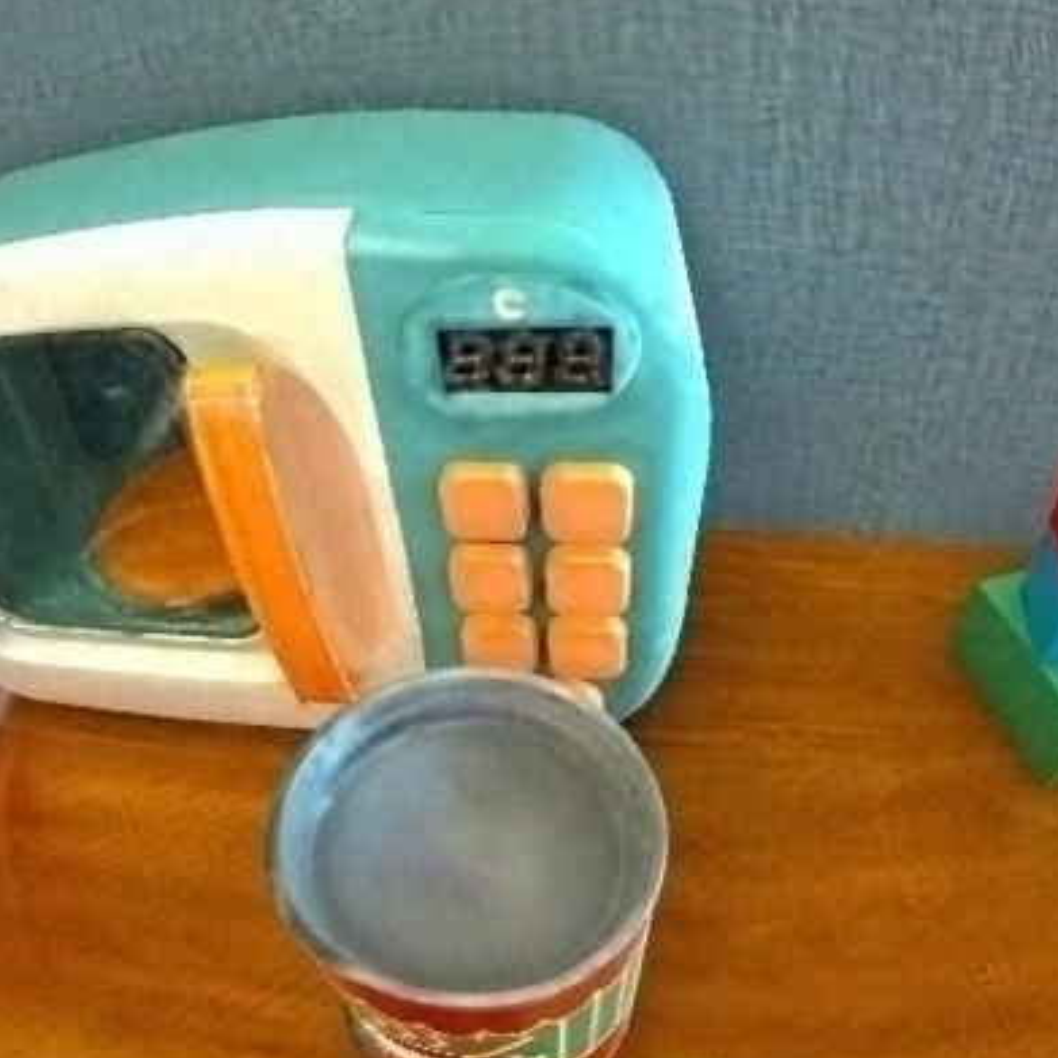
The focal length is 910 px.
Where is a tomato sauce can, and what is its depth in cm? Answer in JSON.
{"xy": [472, 807], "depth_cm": 16.1}
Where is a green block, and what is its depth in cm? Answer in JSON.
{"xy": [1053, 715], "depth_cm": 23.0}
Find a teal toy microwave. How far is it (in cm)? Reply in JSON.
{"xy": [358, 317], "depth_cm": 15.7}
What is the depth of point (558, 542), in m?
0.194
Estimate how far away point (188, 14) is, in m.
0.202
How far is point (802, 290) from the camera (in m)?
0.255
